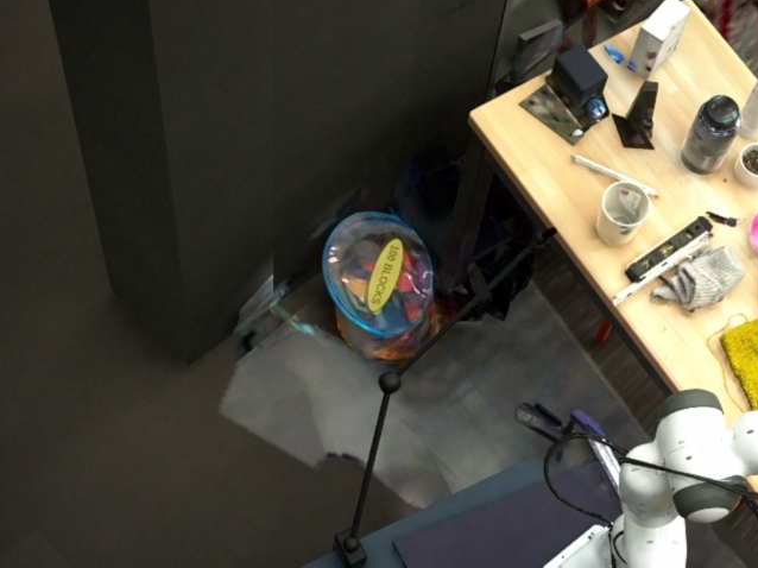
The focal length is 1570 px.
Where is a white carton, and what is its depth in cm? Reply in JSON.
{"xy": [644, 57], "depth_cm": 336.6}
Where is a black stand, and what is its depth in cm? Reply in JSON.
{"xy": [640, 124], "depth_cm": 335.2}
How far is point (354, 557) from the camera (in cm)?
299.4
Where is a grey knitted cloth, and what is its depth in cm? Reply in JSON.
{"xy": [702, 273], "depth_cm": 317.9}
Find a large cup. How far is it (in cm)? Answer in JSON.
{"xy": [613, 216], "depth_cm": 325.5}
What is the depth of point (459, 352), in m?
4.096
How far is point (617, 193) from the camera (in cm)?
319.7
